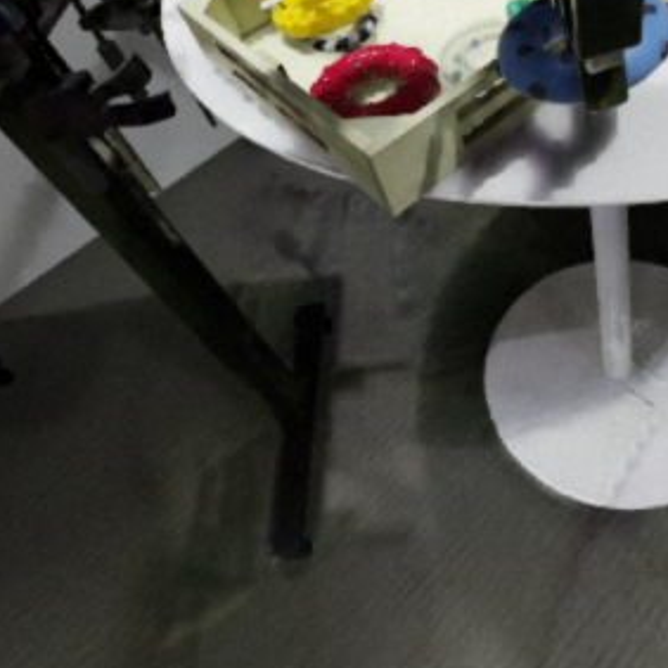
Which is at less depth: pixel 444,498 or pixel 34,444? pixel 444,498
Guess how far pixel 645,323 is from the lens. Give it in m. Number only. 1.41
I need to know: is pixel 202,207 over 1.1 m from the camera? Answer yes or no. Yes.
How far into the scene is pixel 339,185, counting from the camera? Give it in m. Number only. 2.01
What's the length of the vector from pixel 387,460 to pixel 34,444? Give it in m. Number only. 0.89
